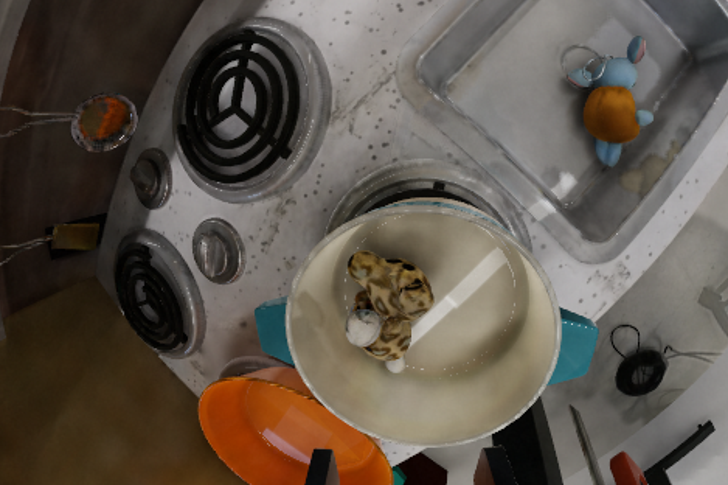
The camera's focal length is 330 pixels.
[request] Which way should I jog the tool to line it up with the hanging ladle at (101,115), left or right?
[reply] left
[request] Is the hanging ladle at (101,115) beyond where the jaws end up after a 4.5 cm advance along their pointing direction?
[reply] Yes
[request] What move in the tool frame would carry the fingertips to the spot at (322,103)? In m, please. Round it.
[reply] 0.05 to the left, 0.13 up and 0.13 forward
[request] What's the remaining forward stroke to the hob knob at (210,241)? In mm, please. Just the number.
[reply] 134
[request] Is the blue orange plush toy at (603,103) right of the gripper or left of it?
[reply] right
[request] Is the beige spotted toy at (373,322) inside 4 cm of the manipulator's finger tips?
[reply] No
